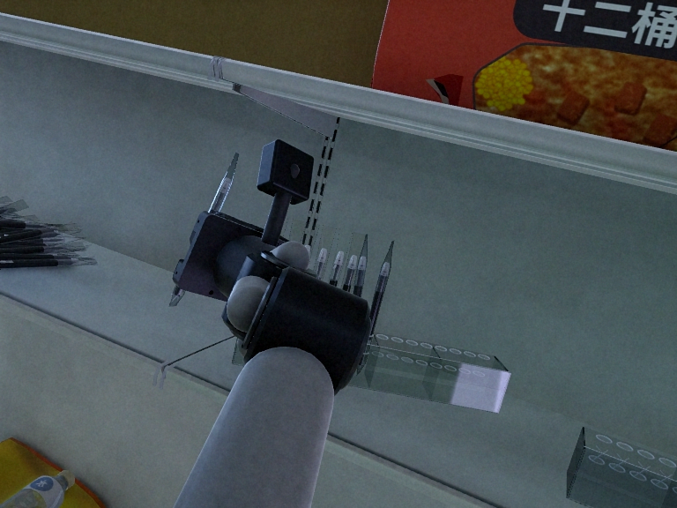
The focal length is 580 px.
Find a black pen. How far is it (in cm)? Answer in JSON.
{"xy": [218, 204], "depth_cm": 55.0}
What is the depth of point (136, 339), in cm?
61.8
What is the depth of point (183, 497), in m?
0.25
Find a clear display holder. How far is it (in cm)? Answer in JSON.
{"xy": [470, 380], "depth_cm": 64.3}
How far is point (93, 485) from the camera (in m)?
1.01
